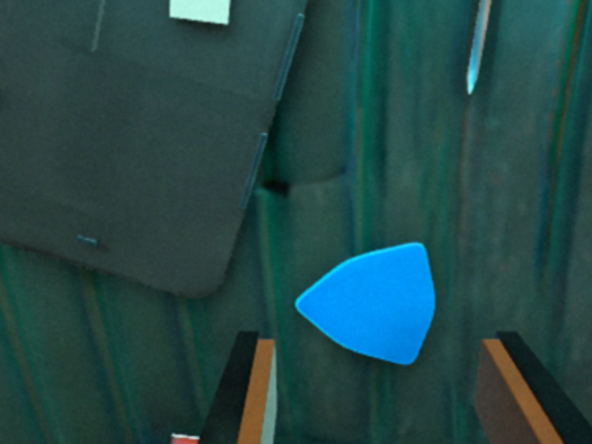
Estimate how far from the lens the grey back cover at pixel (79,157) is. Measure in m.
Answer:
The depth is 0.107 m.
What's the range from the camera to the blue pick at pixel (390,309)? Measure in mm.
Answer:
Maybe 117 mm.
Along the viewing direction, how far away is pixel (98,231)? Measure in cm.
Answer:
Roughly 11.3 cm.
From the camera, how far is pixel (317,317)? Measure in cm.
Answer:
Estimated at 11.8 cm.
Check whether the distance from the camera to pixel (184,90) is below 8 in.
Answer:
Yes.
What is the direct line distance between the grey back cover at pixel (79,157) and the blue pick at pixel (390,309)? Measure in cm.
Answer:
Roughly 7.5 cm.
